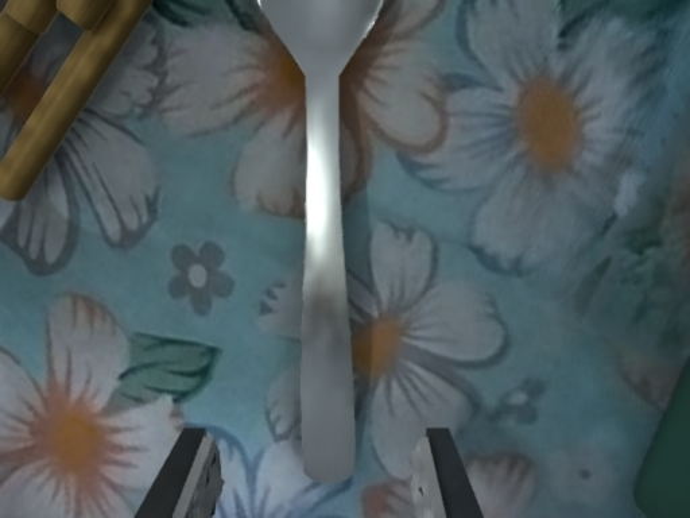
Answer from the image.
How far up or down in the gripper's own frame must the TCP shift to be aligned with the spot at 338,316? up: 0.02 metres
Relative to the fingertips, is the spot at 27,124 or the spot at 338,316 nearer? the spot at 338,316
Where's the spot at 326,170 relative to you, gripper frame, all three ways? right: 0.00 metres, up: 0.05 metres, forward: 0.03 metres
